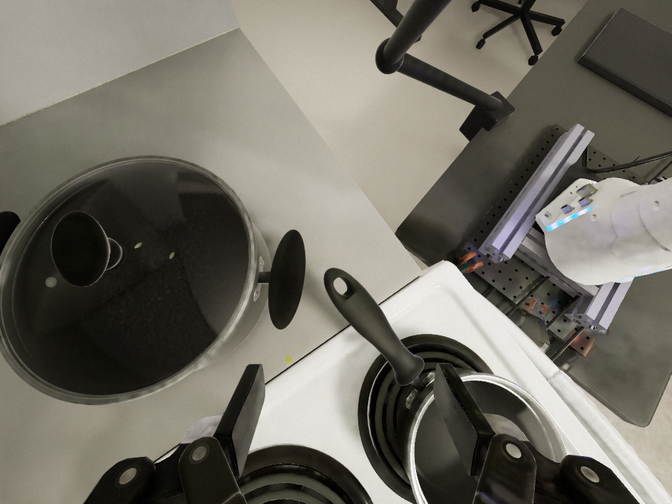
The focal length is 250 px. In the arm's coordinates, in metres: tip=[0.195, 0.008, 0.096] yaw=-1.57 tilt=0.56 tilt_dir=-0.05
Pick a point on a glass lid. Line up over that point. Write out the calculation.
Glass lid: pixel (168, 268)
Going straight down, the gripper lands at: (336, 335)
Gap right in the picture ≈ -0.147 m
Gap up in the picture ≈ 0.062 m
Picture right, in the arm's axes = (cos(yaw), sin(yaw)) = (cos(-1.57), sin(-1.57)) = (0.001, -1.000)
Picture up, in the arm's axes = (-sin(yaw), cos(yaw)) = (1.000, 0.001)
Move = gap right × picture right + gap up × picture up = -0.147 × (0.001, -1.000) + 0.062 × (1.000, 0.001) = (0.062, 0.147) m
Target = tip + move = (0.195, 0.008) + (0.062, 0.147) = (0.257, 0.155) m
Length of the move = √(0.062² + 0.147²) = 0.160 m
Lined up to begin with (within 0.02 m)? 0.160 ≥ 0.02, so no
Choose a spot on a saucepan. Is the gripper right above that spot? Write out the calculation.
Saucepan: pixel (381, 336)
Going straight down, the gripper lands at: (336, 335)
Gap right in the picture ≈ 0.039 m
Gap up in the picture ≈ 0.005 m
Picture right, in the arm's axes = (cos(yaw), sin(yaw)) = (cos(-1.57), sin(-1.57)) = (0.001, -1.000)
Picture up, in the arm's axes = (-sin(yaw), cos(yaw)) = (1.000, 0.001)
Move = gap right × picture right + gap up × picture up = 0.039 × (0.001, -1.000) + 0.005 × (1.000, 0.001) = (0.005, -0.039) m
Target = tip + move = (0.195, 0.008) + (0.005, -0.039) = (0.200, -0.031) m
Length of the move = √(0.005² + (-0.039)²) = 0.039 m
Lined up (within 0.02 m)? 0.039 ≥ 0.02, so no
